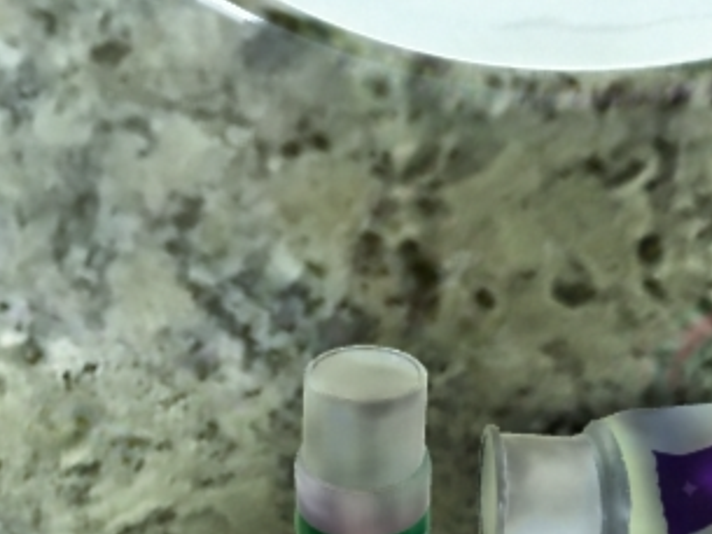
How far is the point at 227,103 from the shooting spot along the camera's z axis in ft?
0.538

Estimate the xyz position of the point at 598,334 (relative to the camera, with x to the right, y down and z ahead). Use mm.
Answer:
(57, 16, 176)

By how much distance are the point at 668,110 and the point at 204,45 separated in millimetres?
100

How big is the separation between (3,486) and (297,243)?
0.095 meters

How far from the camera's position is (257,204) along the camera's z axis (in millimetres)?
170

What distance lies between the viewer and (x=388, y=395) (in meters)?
0.130

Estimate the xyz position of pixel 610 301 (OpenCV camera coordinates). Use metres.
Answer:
(0.059, 0.008, 0.174)

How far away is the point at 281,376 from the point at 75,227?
5.7 centimetres

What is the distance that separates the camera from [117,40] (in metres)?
0.161

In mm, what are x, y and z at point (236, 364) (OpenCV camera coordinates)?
(-27, 23, 182)

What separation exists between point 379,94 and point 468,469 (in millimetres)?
93

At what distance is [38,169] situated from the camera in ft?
0.558

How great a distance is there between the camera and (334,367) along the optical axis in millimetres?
139

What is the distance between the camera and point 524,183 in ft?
0.546

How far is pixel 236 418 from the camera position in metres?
0.186

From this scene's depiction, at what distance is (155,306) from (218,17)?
0.066 m

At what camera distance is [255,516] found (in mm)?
194
